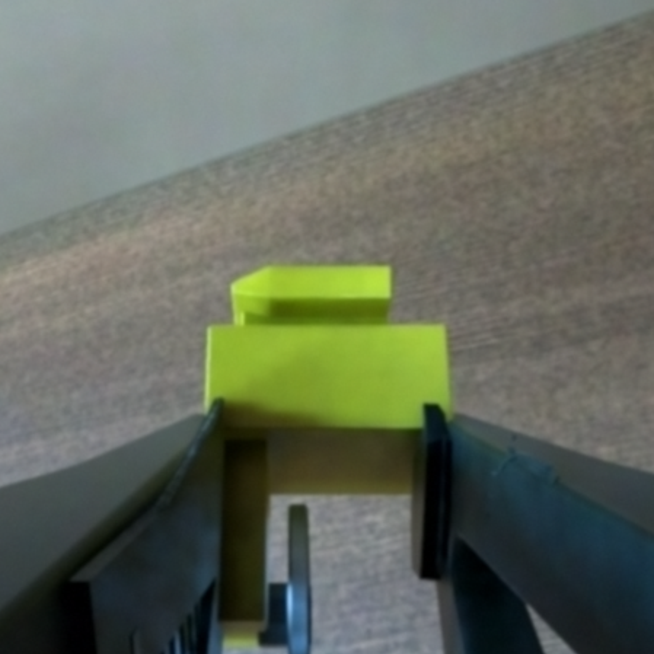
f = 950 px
Need the farther of the yellow-green block @ <322, 391> and the point at <188, 293> from the camera. Answer in a sentence.
Checking the yellow-green block @ <322, 391> against the point at <188, 293>, the farther from the camera turns out to be the point at <188, 293>.
Could you check if the point at <627, 162> is closer to the camera than 30 inches? (Y/N)
Y
How far from the camera would you say the point at <114, 0> is? Answer in a sentence.
The distance between the lens and the point at <114, 0> is 14.5 inches.
For this image, determine the depth of the point at <571, 276>. Answer in a sentence.
In this image, the depth of the point at <571, 276> is roughly 14.3 inches.
Are the camera and the point at <329, 273> less than 2.9 inches apart? (Y/N)
N
